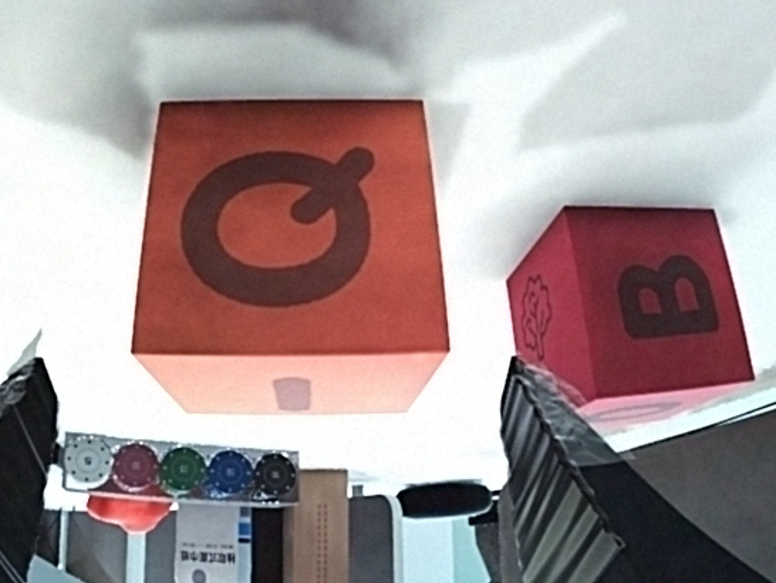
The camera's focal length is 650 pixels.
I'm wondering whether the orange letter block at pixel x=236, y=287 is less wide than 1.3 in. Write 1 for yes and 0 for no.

0

